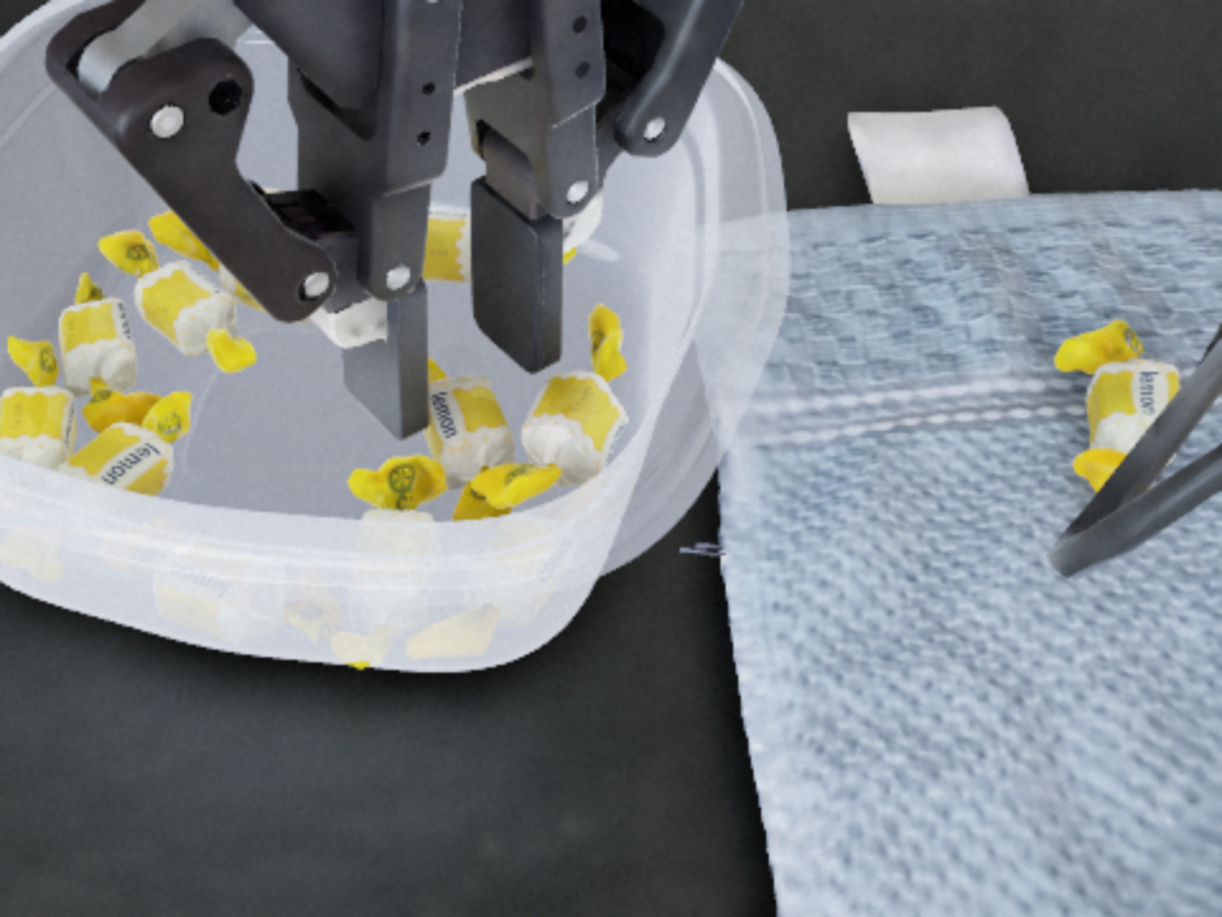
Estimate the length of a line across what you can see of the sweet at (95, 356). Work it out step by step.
Actual size ≈ 1.5 cm
Edges: (64, 369), (132, 342)
Apparent size = √((132 - 64)² + (369 - 342)²) = 73 px
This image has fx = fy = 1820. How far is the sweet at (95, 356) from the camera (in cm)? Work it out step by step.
Distance = focal length × actual size / apparent size = 1820 × 1.5 / 73 = 37.4 cm
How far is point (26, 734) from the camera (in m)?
0.324
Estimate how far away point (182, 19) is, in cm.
27.3
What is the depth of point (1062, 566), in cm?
18.6
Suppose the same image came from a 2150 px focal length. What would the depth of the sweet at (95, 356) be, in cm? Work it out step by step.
Distance = focal length × actual size / apparent size = 2150 × 1.5 / 73 = 44.2 cm
